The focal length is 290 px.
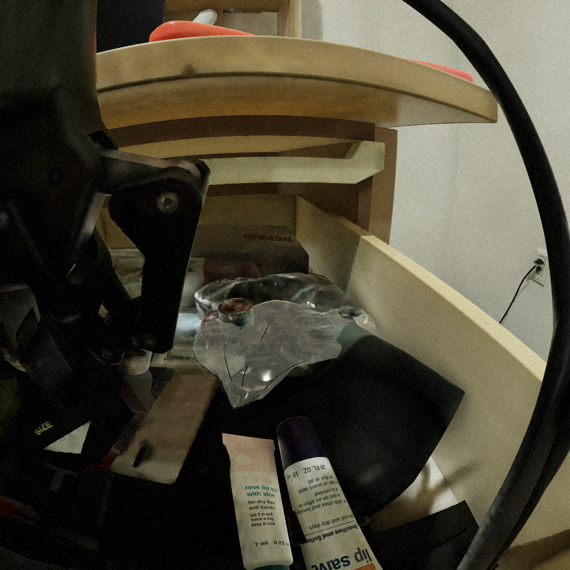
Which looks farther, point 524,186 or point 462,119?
point 524,186

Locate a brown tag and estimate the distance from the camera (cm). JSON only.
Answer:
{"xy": [167, 439], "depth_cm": 11.5}

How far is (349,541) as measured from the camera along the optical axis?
0.070 metres

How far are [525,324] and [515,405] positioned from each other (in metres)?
1.027

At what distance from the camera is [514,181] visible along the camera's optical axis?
75.1 cm

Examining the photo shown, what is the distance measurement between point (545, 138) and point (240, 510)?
1112 millimetres

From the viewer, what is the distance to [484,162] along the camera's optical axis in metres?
0.868

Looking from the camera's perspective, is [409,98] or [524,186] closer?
[409,98]

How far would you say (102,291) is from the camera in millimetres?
96

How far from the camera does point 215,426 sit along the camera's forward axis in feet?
0.425

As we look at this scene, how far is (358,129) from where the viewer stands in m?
0.228

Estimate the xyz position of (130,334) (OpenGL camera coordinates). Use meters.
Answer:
(-0.053, -0.017, -0.089)

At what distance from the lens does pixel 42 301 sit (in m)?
0.064

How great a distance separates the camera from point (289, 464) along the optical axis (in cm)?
9.7

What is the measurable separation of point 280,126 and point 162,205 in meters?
0.195

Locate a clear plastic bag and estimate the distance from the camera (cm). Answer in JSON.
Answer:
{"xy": [246, 338], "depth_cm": 17.0}

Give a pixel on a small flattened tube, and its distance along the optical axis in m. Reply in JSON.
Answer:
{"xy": [249, 489], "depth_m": 0.084}

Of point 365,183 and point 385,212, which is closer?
point 365,183

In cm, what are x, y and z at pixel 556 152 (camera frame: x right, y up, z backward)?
(83.2, 40.7, -54.9)

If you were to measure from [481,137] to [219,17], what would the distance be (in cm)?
103.1
